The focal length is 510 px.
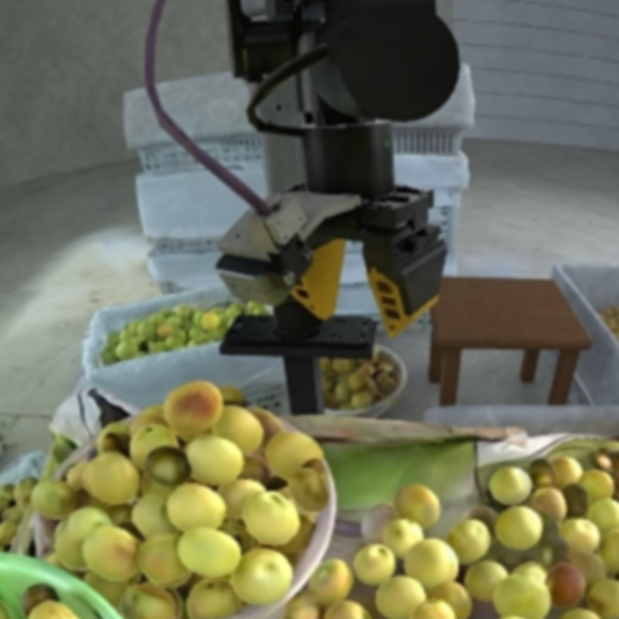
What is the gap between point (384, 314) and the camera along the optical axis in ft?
1.079

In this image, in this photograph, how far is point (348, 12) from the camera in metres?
0.206

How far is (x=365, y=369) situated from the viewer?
1.049 meters

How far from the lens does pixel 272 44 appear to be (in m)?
0.473

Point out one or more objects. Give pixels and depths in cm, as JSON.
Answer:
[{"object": "plum", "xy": [209, 457], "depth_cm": 33.2}]

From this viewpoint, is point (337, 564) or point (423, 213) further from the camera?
point (337, 564)

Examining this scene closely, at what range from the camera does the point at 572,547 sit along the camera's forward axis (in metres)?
0.350

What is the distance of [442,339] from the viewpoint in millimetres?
873

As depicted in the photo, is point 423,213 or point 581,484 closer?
point 423,213

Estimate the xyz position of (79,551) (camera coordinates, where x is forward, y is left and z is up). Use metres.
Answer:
(0.301, 0.162, -0.160)

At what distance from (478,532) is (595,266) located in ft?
3.352

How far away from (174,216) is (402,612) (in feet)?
3.858

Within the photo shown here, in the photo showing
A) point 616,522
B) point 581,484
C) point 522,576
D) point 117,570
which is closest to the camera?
point 117,570

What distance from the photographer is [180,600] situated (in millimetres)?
322

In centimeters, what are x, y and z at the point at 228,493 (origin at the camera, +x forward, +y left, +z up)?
(33.8, 5.8, -12.7)

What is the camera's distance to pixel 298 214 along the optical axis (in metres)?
0.250

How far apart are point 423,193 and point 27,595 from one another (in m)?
0.353

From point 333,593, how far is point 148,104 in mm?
1194
